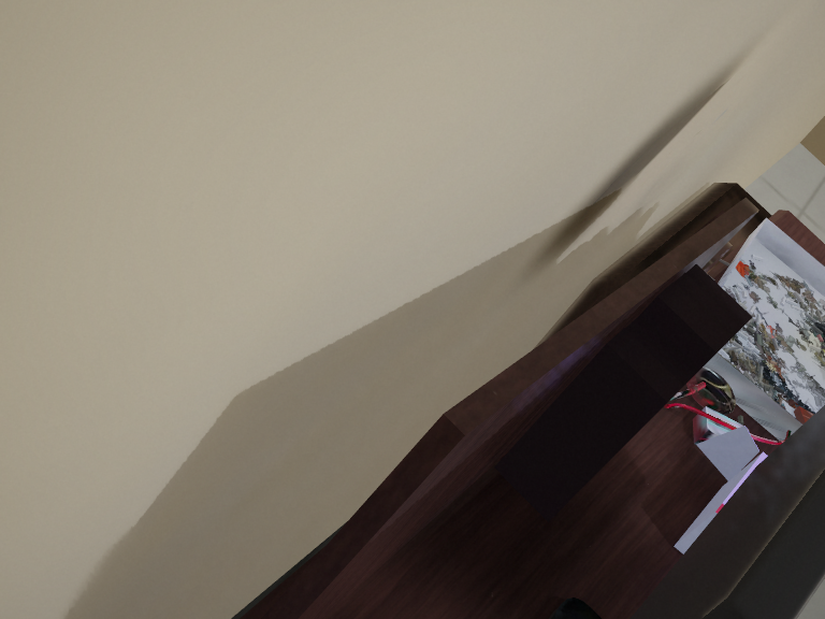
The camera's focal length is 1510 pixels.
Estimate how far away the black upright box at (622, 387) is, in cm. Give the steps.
Physical size ≈ 28.0 cm
Opposite edges: (518, 492), (722, 288)
Size in pixels = √((722 − 518)² + (492 − 288)²) = 288 px
Depth = focal length × physical size / size in pixels = 1510 × 28.0 / 288 = 146.8 cm
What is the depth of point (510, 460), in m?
1.476
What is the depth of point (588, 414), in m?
1.398
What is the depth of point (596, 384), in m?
1.378
